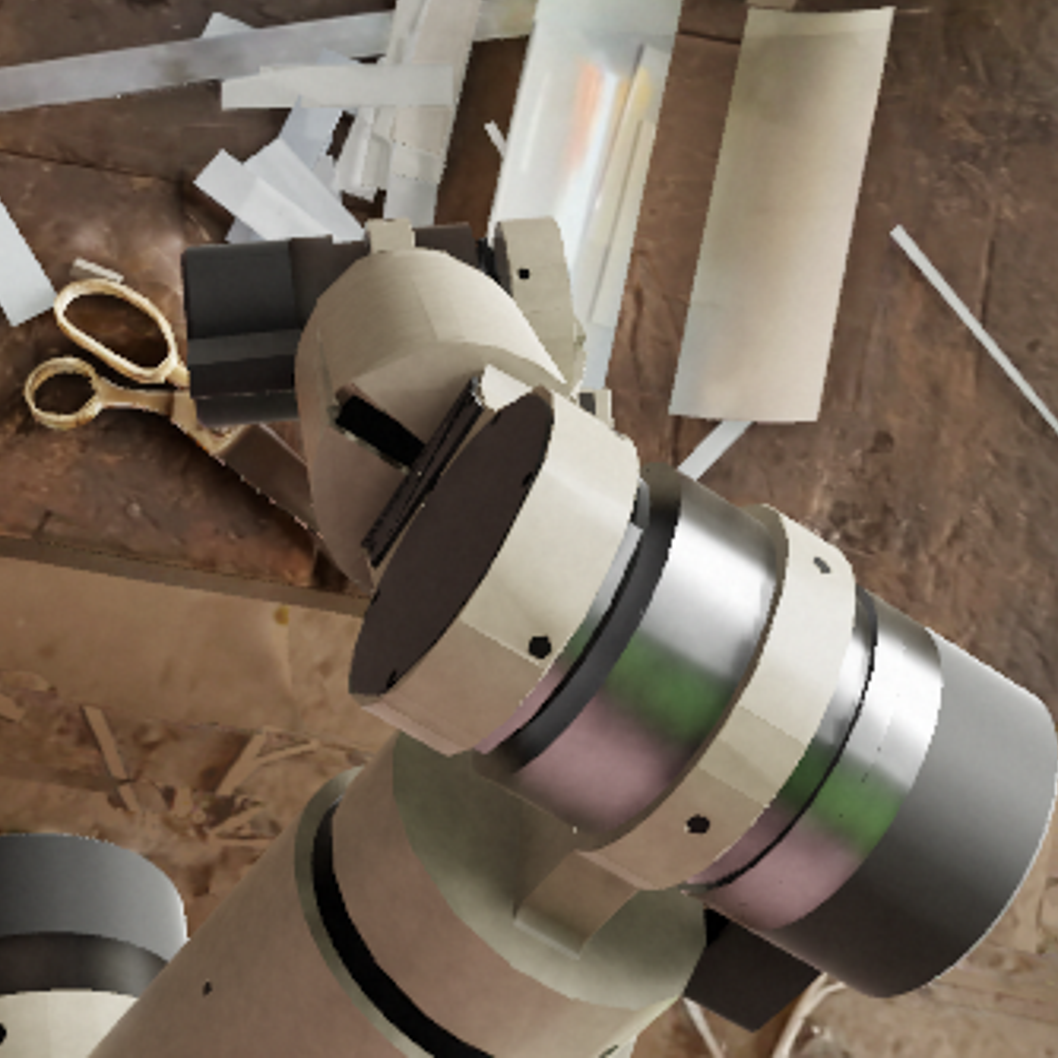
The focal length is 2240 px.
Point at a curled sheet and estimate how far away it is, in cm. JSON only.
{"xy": [777, 248], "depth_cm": 110.7}
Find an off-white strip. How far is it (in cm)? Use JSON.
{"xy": [445, 45], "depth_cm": 113.1}
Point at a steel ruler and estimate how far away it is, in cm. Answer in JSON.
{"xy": [153, 61], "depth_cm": 111.9}
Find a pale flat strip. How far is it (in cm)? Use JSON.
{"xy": [293, 178], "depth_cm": 110.3}
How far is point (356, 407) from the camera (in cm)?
54.1
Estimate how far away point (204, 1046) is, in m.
0.517
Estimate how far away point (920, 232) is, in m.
1.126
